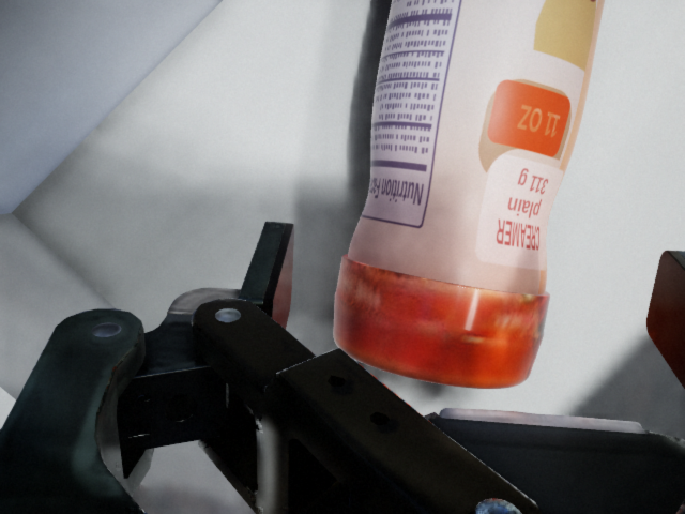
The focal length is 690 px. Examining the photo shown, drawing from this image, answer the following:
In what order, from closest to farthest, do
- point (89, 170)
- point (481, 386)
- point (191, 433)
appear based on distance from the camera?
point (191, 433), point (481, 386), point (89, 170)

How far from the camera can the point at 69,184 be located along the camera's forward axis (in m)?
0.266

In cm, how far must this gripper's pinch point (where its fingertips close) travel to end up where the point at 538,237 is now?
6.6

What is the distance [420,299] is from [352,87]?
0.104m

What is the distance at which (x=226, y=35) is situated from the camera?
26.7 cm

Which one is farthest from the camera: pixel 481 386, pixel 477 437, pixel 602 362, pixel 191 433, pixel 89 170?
pixel 602 362

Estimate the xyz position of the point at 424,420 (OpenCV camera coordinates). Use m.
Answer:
(0.010, 0.020, 0.085)

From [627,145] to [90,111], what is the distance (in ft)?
0.702

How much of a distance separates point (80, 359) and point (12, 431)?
16 mm

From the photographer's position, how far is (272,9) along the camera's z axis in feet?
0.878

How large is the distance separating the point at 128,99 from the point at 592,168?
0.190m

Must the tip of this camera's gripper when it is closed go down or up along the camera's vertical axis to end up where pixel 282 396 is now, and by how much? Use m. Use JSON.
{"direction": "down", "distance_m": 0.019}

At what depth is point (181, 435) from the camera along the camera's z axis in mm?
114

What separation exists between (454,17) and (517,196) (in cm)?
5.8

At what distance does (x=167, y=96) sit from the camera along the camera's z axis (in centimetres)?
26.7

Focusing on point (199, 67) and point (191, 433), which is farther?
point (199, 67)

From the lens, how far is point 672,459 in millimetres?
92

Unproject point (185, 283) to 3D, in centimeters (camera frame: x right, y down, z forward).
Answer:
(-6.3, 1.0, 27.4)

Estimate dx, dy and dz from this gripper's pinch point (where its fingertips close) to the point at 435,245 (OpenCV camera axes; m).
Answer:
(-0.002, -0.003, 0.043)

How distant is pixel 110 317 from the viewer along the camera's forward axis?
0.109 metres

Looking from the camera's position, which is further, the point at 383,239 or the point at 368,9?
the point at 368,9

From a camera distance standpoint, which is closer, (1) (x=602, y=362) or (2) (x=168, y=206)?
(2) (x=168, y=206)

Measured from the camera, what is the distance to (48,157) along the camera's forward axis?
0.244 m

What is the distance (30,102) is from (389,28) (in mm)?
117

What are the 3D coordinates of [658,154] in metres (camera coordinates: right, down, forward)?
(0.134, -0.043, 0.291)

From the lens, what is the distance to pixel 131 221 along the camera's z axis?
0.884 ft

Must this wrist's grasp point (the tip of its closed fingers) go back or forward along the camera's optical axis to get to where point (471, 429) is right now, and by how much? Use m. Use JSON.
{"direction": "back", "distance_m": 0.075}
